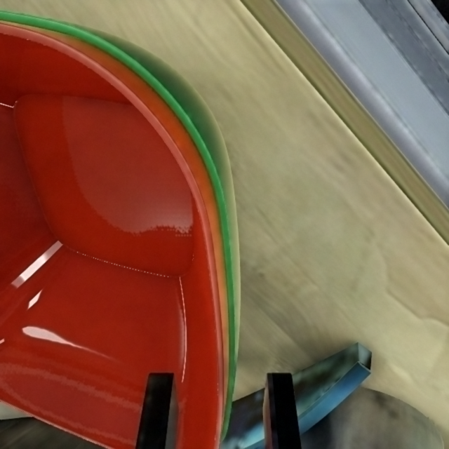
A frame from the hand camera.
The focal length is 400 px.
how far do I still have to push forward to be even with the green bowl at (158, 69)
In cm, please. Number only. 3.5
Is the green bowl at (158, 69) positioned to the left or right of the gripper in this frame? left
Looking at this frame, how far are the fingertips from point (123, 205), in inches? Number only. 5.0
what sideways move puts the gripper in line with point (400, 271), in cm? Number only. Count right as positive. +8.6
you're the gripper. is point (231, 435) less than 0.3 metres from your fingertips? Yes
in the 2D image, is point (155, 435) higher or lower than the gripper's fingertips Lower
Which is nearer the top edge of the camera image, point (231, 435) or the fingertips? The fingertips
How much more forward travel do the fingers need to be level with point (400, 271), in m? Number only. 0.075
